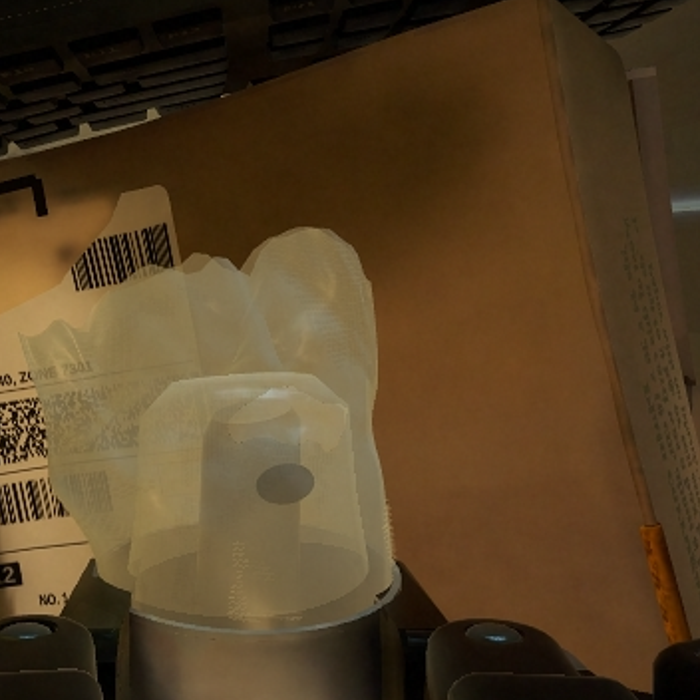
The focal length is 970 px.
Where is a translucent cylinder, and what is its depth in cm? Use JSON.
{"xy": [269, 651], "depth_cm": 10.1}
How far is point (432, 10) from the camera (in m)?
0.25
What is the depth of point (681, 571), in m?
0.24
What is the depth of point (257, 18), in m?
0.23
